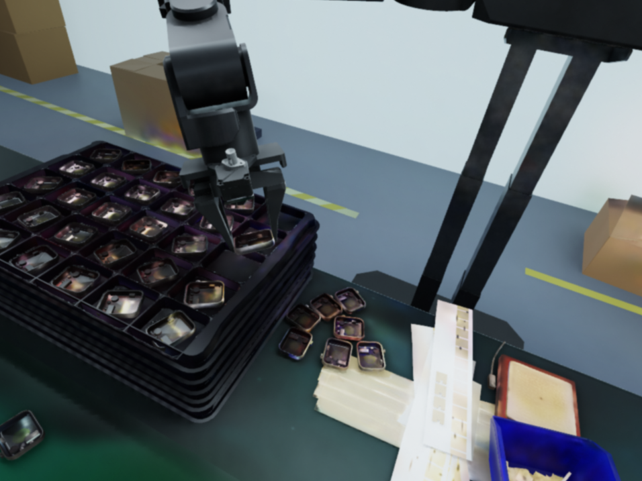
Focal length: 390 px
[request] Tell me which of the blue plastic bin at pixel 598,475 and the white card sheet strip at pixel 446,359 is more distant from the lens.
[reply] white card sheet strip
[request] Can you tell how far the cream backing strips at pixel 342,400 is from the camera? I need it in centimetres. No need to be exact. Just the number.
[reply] 49
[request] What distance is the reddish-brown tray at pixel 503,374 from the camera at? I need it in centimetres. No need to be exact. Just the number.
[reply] 53
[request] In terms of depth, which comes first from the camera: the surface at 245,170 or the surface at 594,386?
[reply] surface at 245,170
